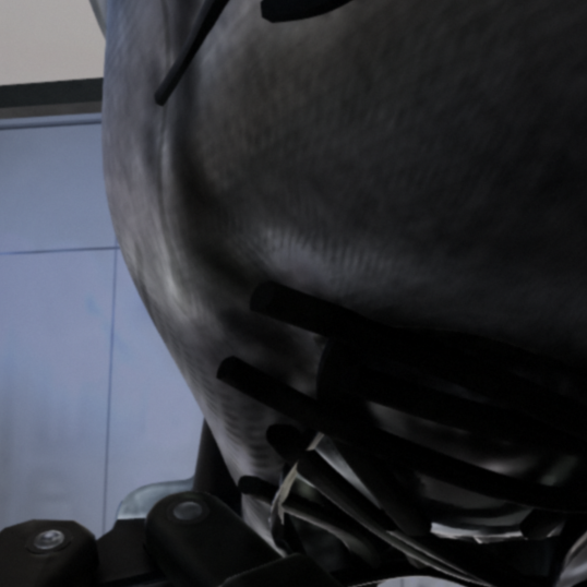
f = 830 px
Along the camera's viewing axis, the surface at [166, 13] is 8 centimetres out.
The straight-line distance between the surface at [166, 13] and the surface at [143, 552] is 7 centimetres.
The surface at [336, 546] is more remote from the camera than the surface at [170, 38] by 16 centimetres.
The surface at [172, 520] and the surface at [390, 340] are 5 centimetres apart.
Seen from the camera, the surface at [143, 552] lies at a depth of 11 centimetres.
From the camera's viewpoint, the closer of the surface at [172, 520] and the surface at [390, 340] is the surface at [390, 340].
